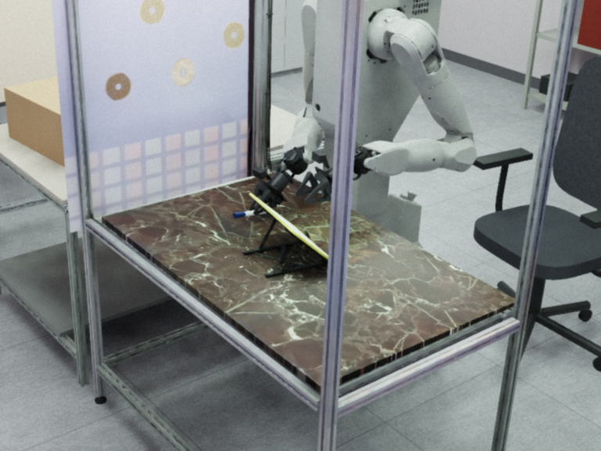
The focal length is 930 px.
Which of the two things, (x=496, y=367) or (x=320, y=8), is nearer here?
(x=320, y=8)

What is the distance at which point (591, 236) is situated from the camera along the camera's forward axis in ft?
11.743

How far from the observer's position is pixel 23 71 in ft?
13.601

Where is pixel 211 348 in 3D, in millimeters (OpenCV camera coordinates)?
(-348, 480, 3663)

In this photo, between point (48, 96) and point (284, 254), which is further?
point (48, 96)

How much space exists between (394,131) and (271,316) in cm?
95.1

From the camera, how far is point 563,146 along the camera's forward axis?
3.732m

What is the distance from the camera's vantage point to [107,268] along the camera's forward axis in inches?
153.63

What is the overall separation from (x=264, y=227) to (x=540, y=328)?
151.2 cm

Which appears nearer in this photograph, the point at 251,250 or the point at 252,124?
the point at 251,250

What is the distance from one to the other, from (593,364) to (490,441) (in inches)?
26.31

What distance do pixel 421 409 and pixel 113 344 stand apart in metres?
1.223

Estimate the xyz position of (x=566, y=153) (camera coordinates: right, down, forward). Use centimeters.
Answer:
(106.1, -28.8, 372.0)

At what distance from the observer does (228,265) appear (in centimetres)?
271.4

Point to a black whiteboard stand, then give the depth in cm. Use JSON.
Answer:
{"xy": [292, 270], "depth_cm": 268.1}

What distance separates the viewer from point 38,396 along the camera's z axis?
334.6cm

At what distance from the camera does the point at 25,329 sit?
3.737m

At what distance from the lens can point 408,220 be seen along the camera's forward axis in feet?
11.248
